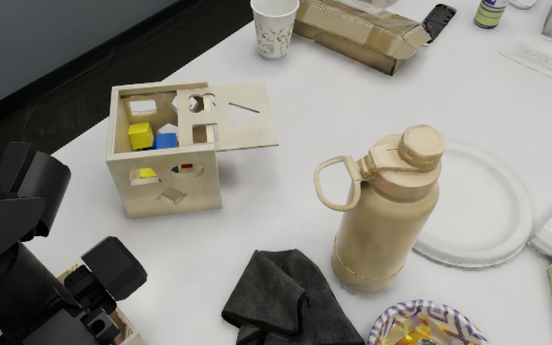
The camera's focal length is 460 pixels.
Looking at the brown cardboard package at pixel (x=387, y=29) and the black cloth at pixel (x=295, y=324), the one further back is the brown cardboard package.
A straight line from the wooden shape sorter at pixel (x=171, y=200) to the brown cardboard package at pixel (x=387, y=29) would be 19.7 inches long.
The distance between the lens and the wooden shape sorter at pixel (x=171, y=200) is 26.3 inches.
